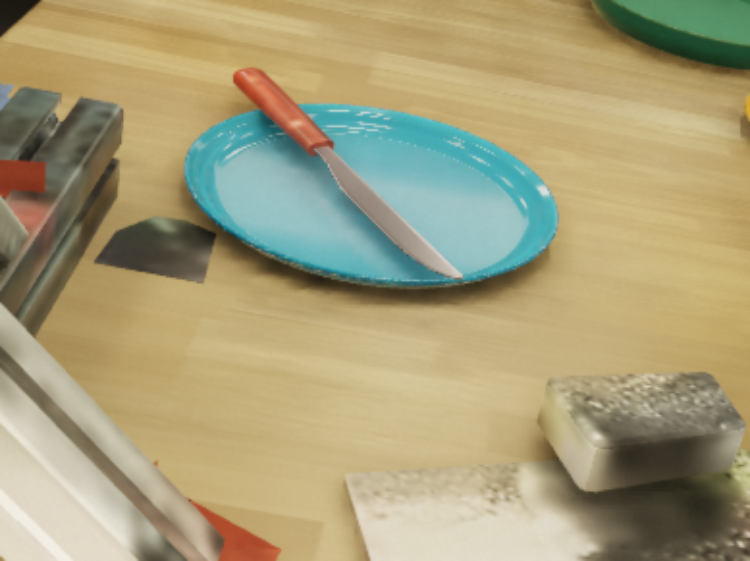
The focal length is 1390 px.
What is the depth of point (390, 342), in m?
0.563
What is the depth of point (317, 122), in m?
0.719
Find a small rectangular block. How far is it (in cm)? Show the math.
Pixel: (691, 428)
Edge pixels: (545, 435), (746, 428)
Size in pixels = sqrt((746 - 545)^2 + (435 - 428)^2) = 201 px
True size ≈ 7.4 cm
Depth = focal length * true size / size in pixels = 1390 * 7.4 / 201 = 51.2 cm
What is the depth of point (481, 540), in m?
0.461
